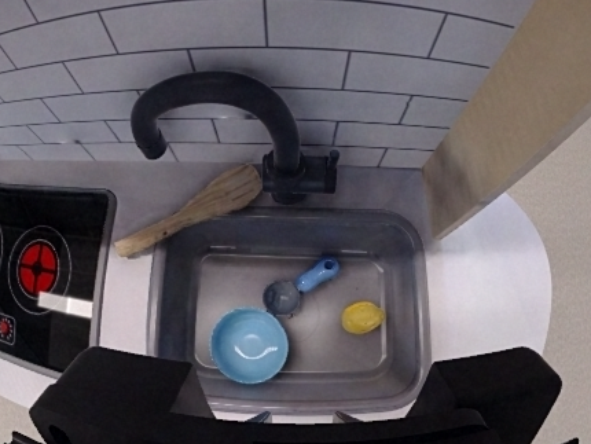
How far is the blue bowl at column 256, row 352 laterally from where the fingertips are?
0.044 meters left to line up with the blue bowl.
how much the gripper must go left-right, up-down and front-back for touching the brown wooden spatula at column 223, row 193?
To get to the brown wooden spatula: 0.068 meters left, 0.063 meters up and 0.188 meters forward.
How far should the hand move laterally to line up with the tap spout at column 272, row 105?
0.015 meters left, roughly.
Compute the displacement from the fingertips to pixel column 252, row 202 in the end-effector frame.
Travel 0.043 meters left, 0.053 meters up and 0.191 meters forward.
